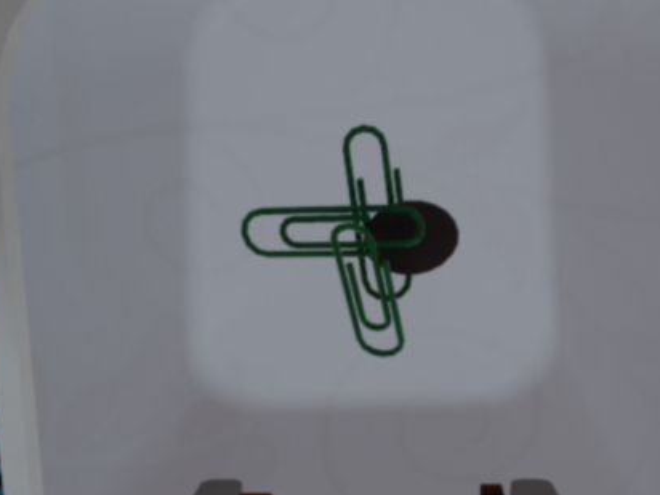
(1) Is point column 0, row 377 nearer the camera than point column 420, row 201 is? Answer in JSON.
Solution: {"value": true}
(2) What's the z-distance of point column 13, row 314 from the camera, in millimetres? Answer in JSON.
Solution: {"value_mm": 95}
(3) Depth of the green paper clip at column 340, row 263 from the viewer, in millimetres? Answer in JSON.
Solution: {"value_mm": 134}
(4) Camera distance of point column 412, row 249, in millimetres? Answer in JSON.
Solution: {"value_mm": 136}
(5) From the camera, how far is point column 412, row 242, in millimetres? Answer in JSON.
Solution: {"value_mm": 132}
